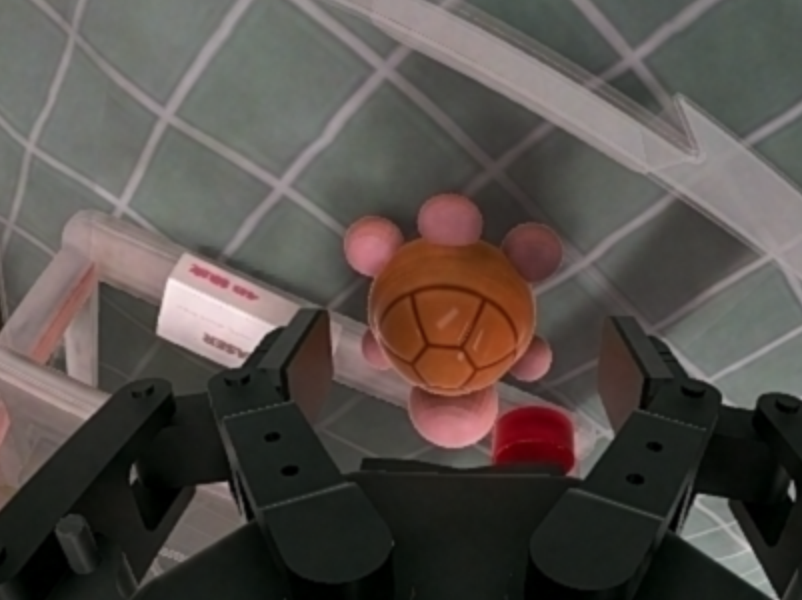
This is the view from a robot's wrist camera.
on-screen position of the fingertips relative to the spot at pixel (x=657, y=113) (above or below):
below
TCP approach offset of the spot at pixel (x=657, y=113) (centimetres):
0.9
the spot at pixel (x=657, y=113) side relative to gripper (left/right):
right
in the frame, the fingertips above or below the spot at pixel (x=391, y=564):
above
